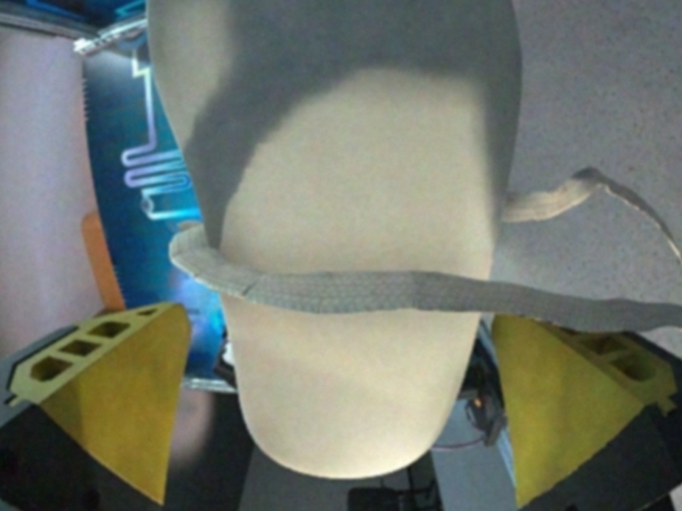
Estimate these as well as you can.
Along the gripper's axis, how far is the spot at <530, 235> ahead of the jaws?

About 0.272 m, forward only.

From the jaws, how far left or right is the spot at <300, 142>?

Approximately 0.010 m left.

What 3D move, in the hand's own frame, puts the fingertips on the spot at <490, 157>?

Move 0.038 m right, 0.051 m up and 0.006 m forward.

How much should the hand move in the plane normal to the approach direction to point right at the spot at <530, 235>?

To center the spot at <530, 235> on the tool axis, the gripper moves 0.261 m right and 0.117 m down.

